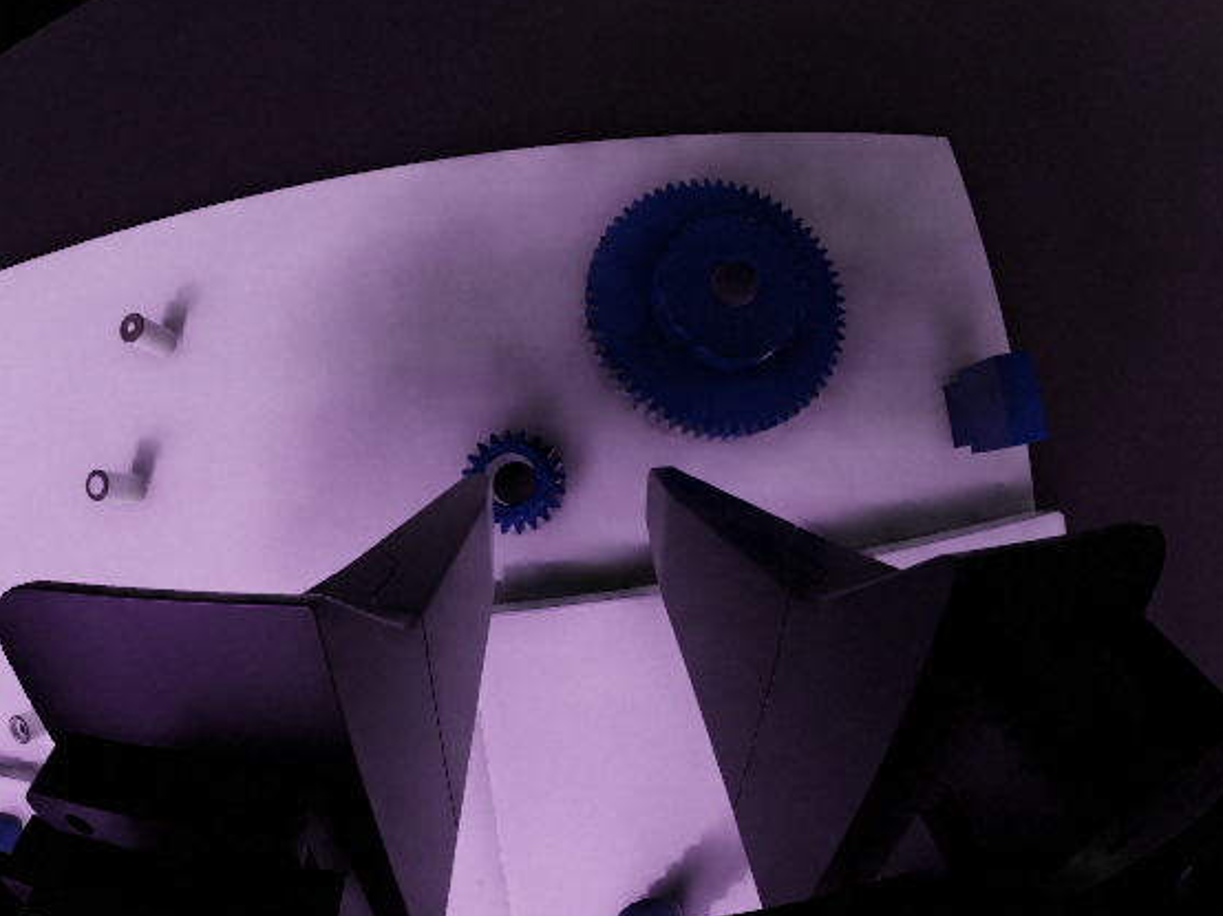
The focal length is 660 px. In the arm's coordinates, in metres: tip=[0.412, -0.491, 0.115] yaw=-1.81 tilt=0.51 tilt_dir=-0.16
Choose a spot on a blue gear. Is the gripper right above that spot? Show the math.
Blue gear: at (541, 469)
Where the gripper would land: (565, 503)
Error right in the image ≈ -0.005 m
Error up in the image ≈ 0.006 m
Image right, in the arm's axes = (cos(yaw), sin(yaw)) = (cos(-1.81), sin(-1.81)) = (-0.237, -0.972)
Image up, in the arm's axes = (-sin(yaw), cos(yaw)) = (0.972, -0.237)
Move = error right · image right + error up · image up = -0.005 · (-0.237, -0.972) + 0.006 · (0.972, -0.237) = (0.007, 0.003) m
Goal = tip + move = (0.412, -0.491) + (0.007, 0.003) = (0.419, -0.488) m
Distance to move = √(0.007² + 0.003²) = 0.008 m
Lined up (within 0.02 m)? 0.008 < 0.02, so yes
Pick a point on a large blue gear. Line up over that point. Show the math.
Large blue gear: at (698, 356)
Where the gripper would land: (565, 503)
Error right in the image ≈ 0.030 m
Error up in the image ≈ 0.029 m
Image right, in the arm's axes = (cos(yaw), sin(yaw)) = (cos(-1.81), sin(-1.81)) = (-0.237, -0.972)
Image up, in the arm's axes = (-sin(yaw), cos(yaw)) = (0.972, -0.237)
Move = error right · image right + error up · image up = 0.030 · (-0.237, -0.972) + 0.029 · (0.972, -0.237) = (0.021, -0.036) m
Goal = tip + move = (0.412, -0.491) + (0.021, -0.036) = (0.433, -0.527) m
Distance to move = √(0.021² + (-0.036)²) = 0.042 m
Already lined up (within 0.02 m)? 0.042 ≥ 0.02, so no
